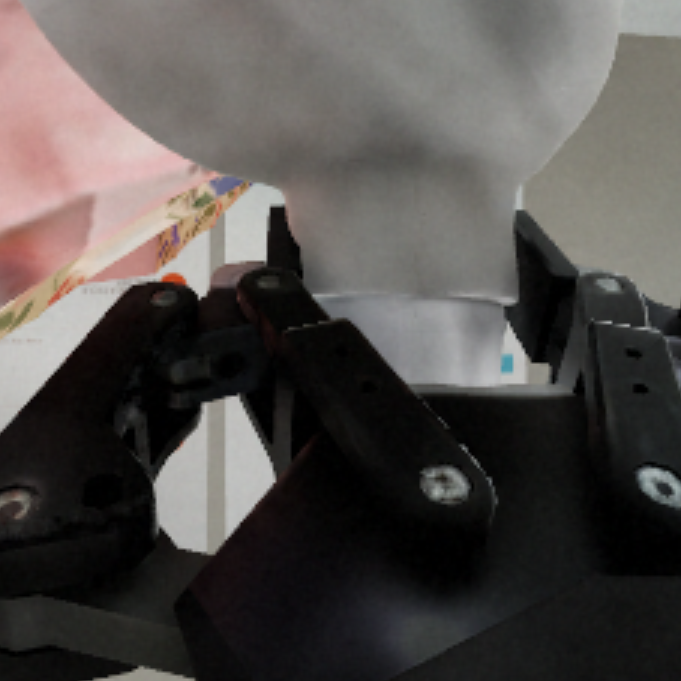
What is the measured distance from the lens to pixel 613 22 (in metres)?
0.138

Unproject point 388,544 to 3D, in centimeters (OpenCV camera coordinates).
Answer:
(0.5, 2.2, 7.8)

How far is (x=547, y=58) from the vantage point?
13.4 cm

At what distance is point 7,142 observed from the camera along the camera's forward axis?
0.186 m

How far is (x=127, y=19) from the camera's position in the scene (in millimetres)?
98

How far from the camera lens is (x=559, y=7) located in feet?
0.414

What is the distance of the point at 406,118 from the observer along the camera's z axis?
111mm

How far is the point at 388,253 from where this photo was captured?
12.8cm

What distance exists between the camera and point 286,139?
12.1cm

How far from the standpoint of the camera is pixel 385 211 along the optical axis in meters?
0.128

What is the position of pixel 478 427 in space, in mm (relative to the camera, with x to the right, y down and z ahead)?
(19, 11, 97)

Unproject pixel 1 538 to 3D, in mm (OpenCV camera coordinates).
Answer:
(-36, 20, 72)
